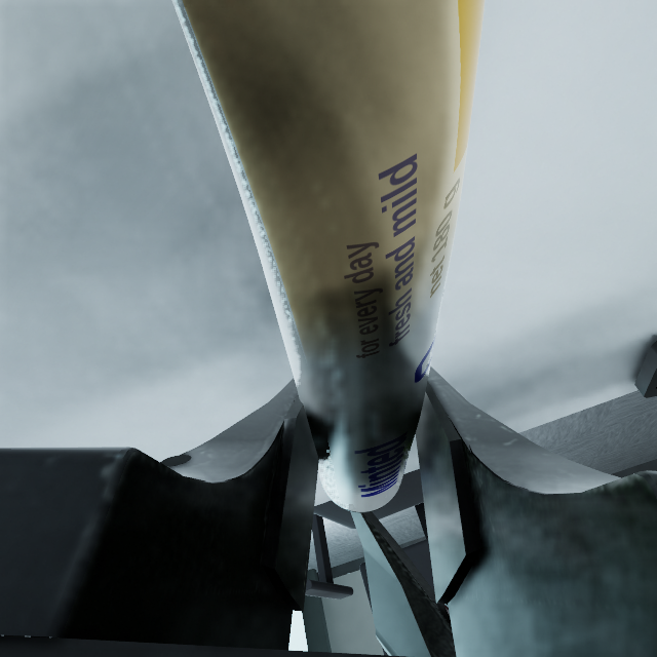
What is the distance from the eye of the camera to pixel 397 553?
0.20 m

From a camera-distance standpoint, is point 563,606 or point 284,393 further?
point 284,393

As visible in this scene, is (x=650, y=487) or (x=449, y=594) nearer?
(x=650, y=487)

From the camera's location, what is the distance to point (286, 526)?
8.6 centimetres

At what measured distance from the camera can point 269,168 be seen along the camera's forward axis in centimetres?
4.0

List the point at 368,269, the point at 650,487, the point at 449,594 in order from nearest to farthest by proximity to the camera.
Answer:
the point at 650,487 < the point at 368,269 < the point at 449,594

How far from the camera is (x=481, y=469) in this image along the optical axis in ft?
0.24

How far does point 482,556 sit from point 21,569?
69 mm

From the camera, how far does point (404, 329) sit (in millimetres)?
71

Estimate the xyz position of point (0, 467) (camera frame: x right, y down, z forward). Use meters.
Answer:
(-0.024, 0.010, 0.033)

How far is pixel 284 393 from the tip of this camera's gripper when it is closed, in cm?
3.6

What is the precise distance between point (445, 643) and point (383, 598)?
1.53 inches

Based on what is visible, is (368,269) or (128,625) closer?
(128,625)

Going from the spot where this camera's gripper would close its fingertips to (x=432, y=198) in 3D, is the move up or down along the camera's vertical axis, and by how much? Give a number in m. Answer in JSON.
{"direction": "up", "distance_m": 0.026}

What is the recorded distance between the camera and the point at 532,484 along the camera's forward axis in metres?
0.06

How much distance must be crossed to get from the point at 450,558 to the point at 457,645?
0.03 m

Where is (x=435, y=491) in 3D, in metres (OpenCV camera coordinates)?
(0.025, 0.038, 0.105)

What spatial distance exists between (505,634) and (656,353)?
11.34 inches

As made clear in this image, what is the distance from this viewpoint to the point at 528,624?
0.06m

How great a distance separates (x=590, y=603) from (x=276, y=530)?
2.09 inches

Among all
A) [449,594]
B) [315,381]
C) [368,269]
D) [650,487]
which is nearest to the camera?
[650,487]

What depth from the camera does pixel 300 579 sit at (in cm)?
10.5

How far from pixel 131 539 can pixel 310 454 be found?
0.09 metres

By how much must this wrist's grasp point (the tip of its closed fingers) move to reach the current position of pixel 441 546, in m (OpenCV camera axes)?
(0.013, 0.038, -0.041)

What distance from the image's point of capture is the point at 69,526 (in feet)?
0.10

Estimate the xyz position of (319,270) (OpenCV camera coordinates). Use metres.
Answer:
(-0.001, -0.007, 0.052)
